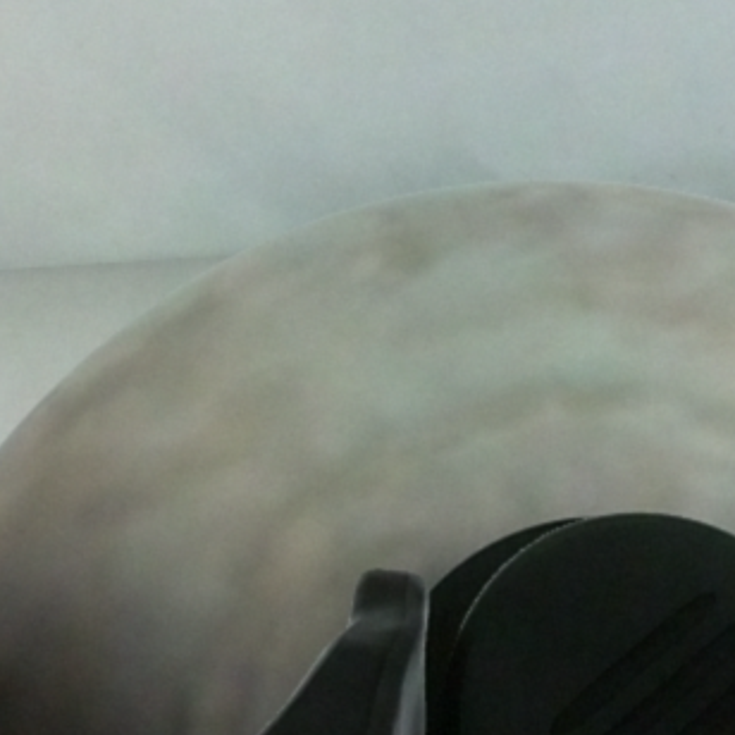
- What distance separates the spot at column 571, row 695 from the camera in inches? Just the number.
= 3.4
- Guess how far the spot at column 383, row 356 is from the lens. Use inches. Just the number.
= 5.7
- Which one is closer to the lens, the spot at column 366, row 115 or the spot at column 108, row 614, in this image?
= spot at column 108, row 614
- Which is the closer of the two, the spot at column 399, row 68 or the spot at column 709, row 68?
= spot at column 709, row 68
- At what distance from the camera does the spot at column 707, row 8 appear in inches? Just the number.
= 14.0
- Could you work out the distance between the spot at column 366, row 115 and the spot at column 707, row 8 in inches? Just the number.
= 7.4
